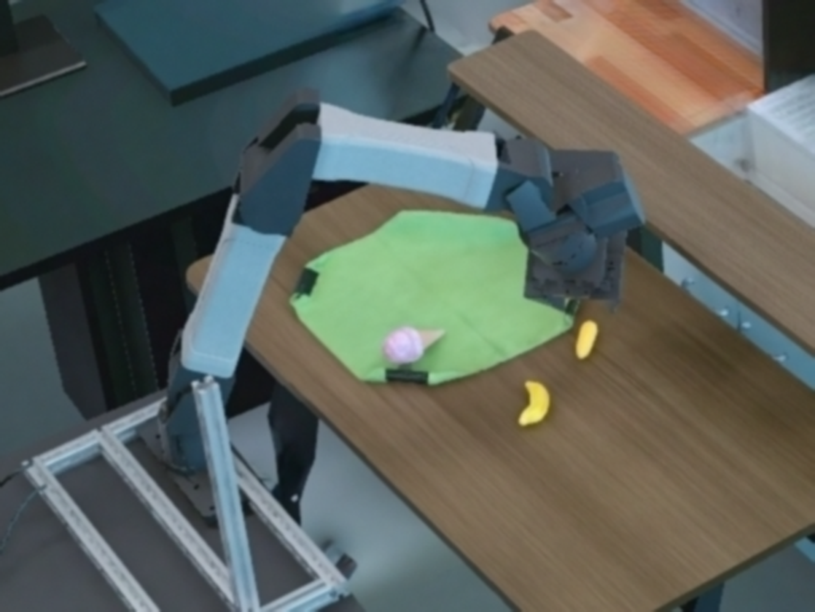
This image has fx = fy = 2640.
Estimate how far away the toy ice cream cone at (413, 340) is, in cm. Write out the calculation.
Real span ≈ 3.7 cm
Edges: (413, 328), (413, 361)
Span in the image = 361 - 328 = 33 px
Distance = focal length * real span / span in the image = 2640 * 3.7 / 33 = 296.0 cm
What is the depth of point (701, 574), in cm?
260.7
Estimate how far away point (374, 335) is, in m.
2.952
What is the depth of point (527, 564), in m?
2.641
